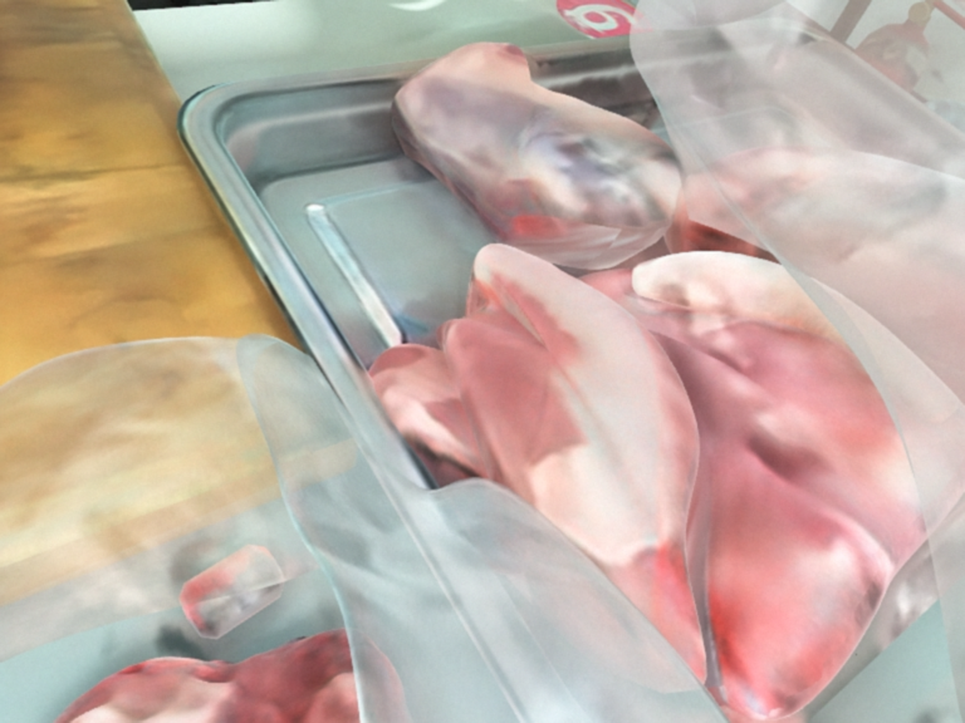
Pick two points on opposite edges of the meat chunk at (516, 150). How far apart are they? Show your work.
Physical size: about 13.7 cm
Endpoints: (407, 81), (658, 240)
Size in the image = sqrt((658 - 407)^2 + (240 - 81)^2) = 297 px
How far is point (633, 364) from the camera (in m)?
0.23
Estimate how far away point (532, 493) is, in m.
0.19
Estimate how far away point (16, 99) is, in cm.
28.2
